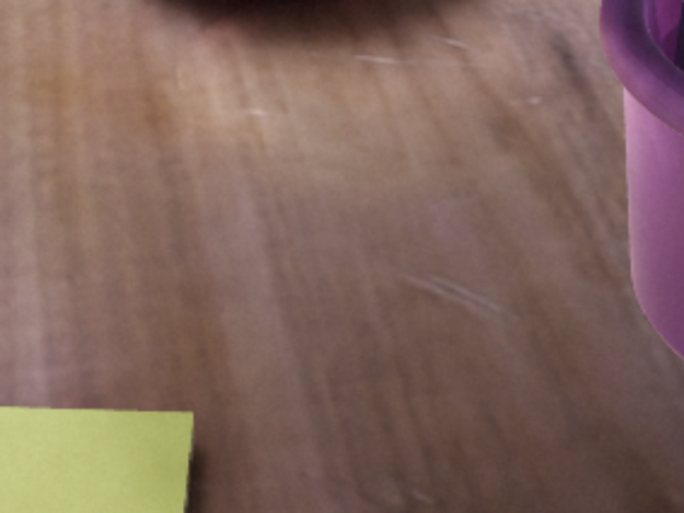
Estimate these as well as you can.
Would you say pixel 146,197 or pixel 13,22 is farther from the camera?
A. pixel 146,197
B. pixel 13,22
B.

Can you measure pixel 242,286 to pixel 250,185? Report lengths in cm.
2.7 cm

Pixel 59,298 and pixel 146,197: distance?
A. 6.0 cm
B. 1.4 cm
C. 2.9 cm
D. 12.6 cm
C.

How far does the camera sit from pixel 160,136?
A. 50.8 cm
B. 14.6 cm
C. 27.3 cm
C.

